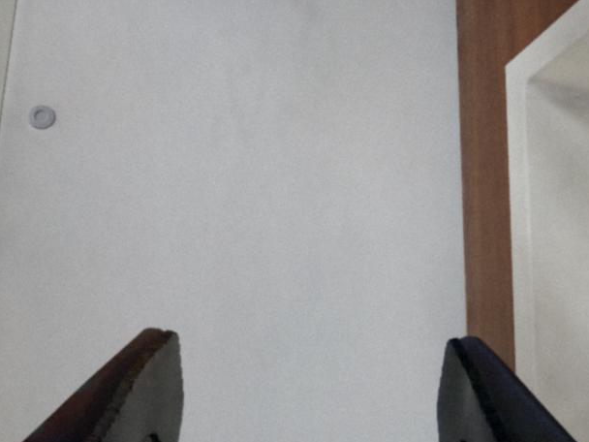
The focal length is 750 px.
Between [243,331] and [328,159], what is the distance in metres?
0.151

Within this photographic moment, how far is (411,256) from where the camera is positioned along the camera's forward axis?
59.0 cm

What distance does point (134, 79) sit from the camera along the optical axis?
590 mm

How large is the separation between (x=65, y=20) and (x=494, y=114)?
0.337 meters

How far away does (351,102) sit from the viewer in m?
0.615

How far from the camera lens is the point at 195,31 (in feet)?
1.995

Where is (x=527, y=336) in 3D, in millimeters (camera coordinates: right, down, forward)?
(115, 57, 367)

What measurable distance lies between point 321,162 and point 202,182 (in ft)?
0.310

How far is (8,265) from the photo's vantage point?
542 mm

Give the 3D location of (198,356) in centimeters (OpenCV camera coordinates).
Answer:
(-6.9, 9.7, 54.6)

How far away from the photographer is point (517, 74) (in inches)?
15.55

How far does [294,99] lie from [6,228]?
0.775 feet

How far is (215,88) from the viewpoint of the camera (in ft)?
1.965

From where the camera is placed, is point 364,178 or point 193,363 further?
point 364,178

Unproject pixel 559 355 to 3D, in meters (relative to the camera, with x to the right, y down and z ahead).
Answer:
(0.129, 0.065, 0.359)

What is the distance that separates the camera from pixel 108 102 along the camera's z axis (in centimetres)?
58.2

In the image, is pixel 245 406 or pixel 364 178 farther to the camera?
pixel 364 178

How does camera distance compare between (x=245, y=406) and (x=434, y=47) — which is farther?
(x=434, y=47)

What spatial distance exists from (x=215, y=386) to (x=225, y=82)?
0.235 m

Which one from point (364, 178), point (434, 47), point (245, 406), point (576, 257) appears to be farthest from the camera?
point (434, 47)

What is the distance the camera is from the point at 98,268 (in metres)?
0.551

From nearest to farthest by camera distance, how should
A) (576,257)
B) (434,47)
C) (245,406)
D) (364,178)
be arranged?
(576,257)
(245,406)
(364,178)
(434,47)

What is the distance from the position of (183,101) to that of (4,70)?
13.3 centimetres
